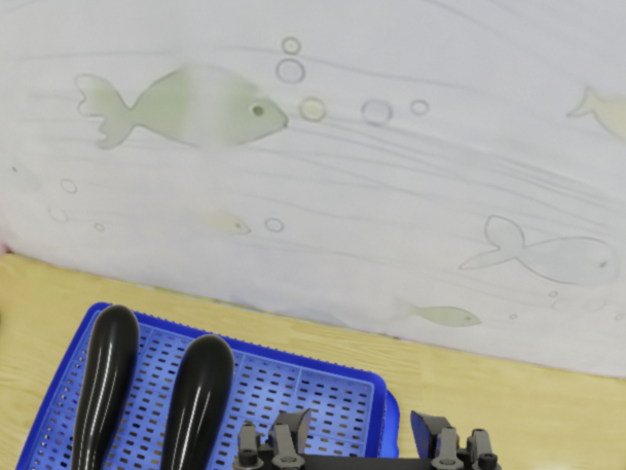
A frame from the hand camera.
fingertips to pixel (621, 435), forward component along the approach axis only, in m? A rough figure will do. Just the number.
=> 0.22
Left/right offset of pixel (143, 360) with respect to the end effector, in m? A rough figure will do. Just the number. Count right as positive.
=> -0.18
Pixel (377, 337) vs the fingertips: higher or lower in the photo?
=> higher
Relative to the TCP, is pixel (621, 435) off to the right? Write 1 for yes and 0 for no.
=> 1
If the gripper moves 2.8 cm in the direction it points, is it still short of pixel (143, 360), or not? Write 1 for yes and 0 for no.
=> 1
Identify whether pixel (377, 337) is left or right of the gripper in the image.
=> right
